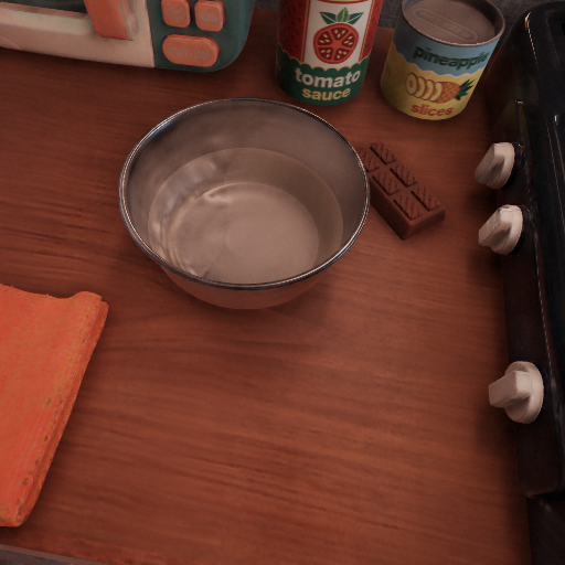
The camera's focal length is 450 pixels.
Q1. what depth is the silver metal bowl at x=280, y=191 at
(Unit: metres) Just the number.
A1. 0.278

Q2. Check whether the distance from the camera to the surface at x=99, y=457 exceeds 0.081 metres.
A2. Yes.

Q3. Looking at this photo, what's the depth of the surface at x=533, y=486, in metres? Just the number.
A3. 0.189

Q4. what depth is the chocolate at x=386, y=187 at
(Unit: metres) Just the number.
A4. 0.270

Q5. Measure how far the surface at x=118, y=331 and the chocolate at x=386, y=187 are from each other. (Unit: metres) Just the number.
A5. 0.171

